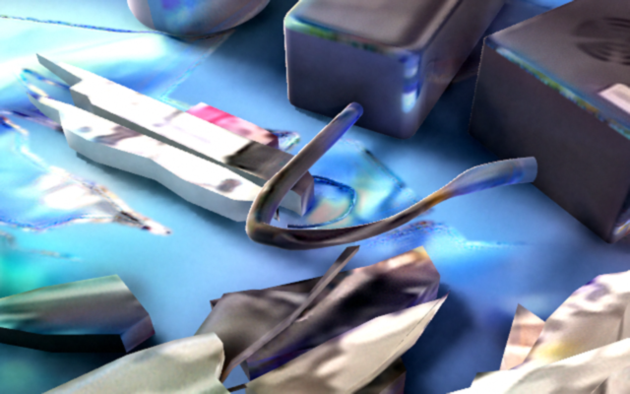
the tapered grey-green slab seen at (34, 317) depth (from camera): 0.213 meters
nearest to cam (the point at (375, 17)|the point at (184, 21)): The point at (375, 17)
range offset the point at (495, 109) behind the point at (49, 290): 0.045 meters
